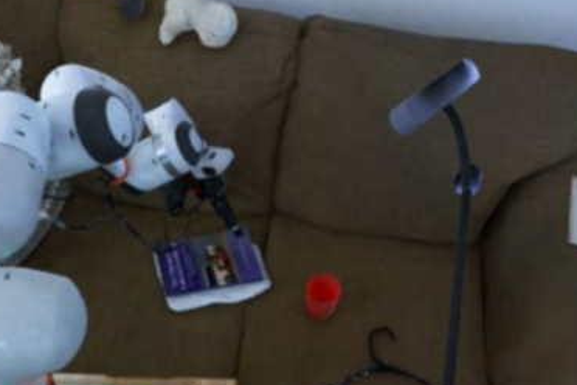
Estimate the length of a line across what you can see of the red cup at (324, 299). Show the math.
Real size ≈ 9.9 cm
Opposite edges: (324, 273), (324, 318)
Apparent size = 318 − 273 = 45 px
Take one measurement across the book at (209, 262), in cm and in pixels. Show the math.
Real size ≈ 22.4 cm
Opposite edges: (160, 272), (254, 254)
Apparent size = √((254 − 160)² + (272 − 254)²) = 96 px
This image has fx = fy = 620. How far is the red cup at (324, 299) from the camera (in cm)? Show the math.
Depth = focal length × real size ÷ apparent size = 620 × 9.9 ÷ 45 = 136.4 cm
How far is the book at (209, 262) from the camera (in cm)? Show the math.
Depth = focal length × real size ÷ apparent size = 620 × 22.4 ÷ 96 = 144.7 cm
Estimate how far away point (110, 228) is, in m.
1.510
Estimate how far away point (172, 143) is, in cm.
120.2
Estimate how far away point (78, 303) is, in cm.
63.0
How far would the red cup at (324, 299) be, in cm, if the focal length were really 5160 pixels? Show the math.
Depth = focal length × real size ÷ apparent size = 5160 × 9.9 ÷ 45 = 1135.2 cm
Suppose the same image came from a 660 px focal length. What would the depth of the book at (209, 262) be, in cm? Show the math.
Depth = focal length × real size ÷ apparent size = 660 × 22.4 ÷ 96 = 154.0 cm
